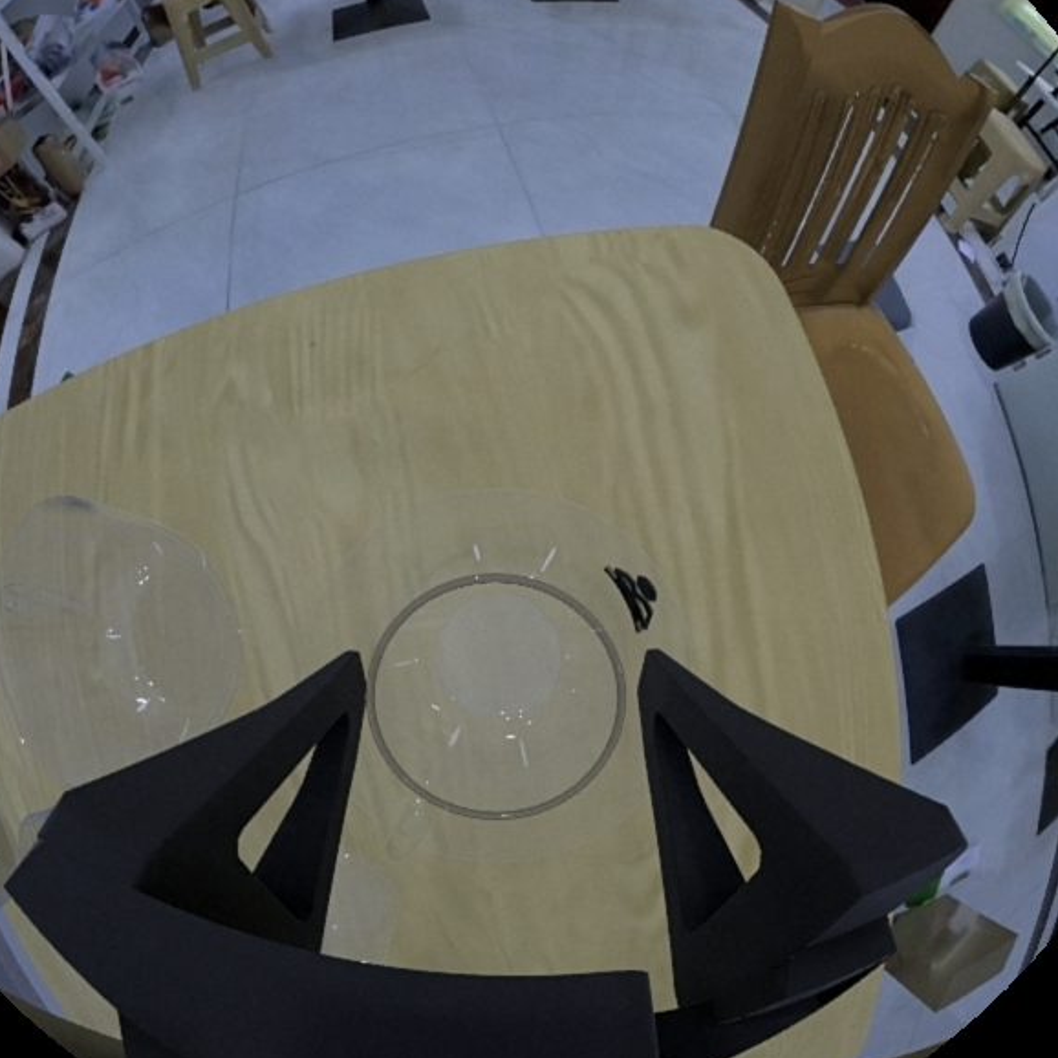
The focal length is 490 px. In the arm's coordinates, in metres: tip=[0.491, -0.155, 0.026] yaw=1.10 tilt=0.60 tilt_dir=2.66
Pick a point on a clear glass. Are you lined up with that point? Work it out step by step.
Clear glass: at (489, 696)
Going straight down, the gripper lands at: (502, 647)
Error right in the picture: about -0.005 m
Error up in the picture: about -0.017 m
Picture right, in the arm's axes = (cos(yaw), sin(yaw)) = (cos(1.10), sin(1.10)) = (0.454, 0.891)
Picture up, in the arm's axes = (-sin(yaw), cos(yaw)) = (-0.891, 0.454)
Move = error right * picture right + error up * picture up = -0.005 * (0.454, 0.891) + (-0.017) * (-0.891, 0.454) = (0.013, -0.012) m
New position = tip + move = (0.491, -0.155) + (0.013, -0.012) = (0.504, -0.167) m
Length of the move = sqrt(0.013^2 + (-0.012)^2) = 0.018 m
Lined up (within 0.02 m)? 0.018 < 0.02, so yes
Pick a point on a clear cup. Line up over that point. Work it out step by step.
Clear cup: at (112, 659)
Going straight down, the gripper lands at: (502, 647)
Error right in the picture: about -0.176 m
Error up in the picture: about -0.025 m
Picture right, in the arm's axes = (cos(yaw), sin(yaw)) = (cos(1.10), sin(1.10)) = (0.454, 0.891)
Picture up, in the arm's axes = (-sin(yaw), cos(yaw)) = (-0.891, 0.454)
Move = error right * picture right + error up * picture up = -0.176 * (0.454, 0.891) + (-0.025) * (-0.891, 0.454) = (-0.058, -0.168) m
New position = tip + move = (0.491, -0.155) + (-0.058, -0.168) = (0.433, -0.323) m
Length of the move = sqrt((-0.058)^2 + (-0.168)^2) = 0.178 m
Already lined up (within 0.02 m)? 0.178 >= 0.02, so no
